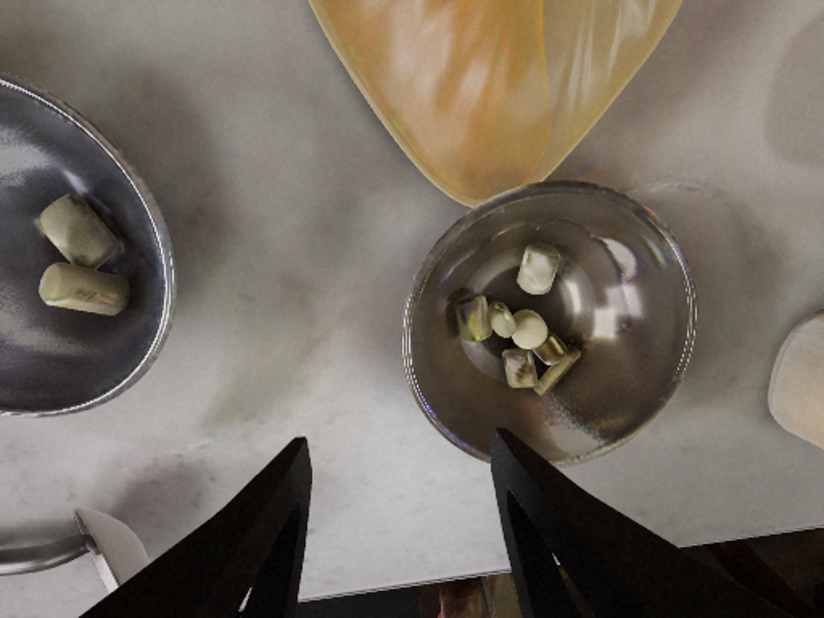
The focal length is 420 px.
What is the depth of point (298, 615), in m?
0.94
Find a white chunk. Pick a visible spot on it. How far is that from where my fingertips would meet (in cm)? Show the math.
Where the fingertips would meet: at (401, 451), depth: about 10.9 cm
White chunk: at (538, 282), depth: about 23.1 cm
Forward = object depth - fingertip depth = 23.1 - 10.9 = 12.2 cm
Right of the fingertips: about 7.2 cm
Down from the fingertips: about -5.1 cm
Total distance = sqrt(forward^2 + right^2 + down^2) = sqrt(12.2^2 + 7.2^2 + (-5.1)^2) = 15.1 cm
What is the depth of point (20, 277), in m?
0.23
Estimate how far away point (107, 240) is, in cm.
21.7
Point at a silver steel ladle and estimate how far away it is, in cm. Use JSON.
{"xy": [107, 541], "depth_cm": 22.3}
